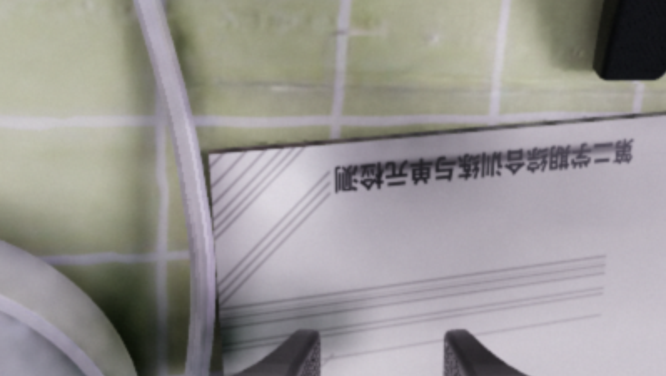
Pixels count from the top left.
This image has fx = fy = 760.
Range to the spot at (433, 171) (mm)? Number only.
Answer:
220
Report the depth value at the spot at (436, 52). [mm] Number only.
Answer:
213
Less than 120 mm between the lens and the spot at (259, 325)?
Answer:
no
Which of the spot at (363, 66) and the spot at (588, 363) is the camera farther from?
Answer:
spot at (588, 363)
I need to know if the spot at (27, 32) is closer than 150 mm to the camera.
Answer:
no
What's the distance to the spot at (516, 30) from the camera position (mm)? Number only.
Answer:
216
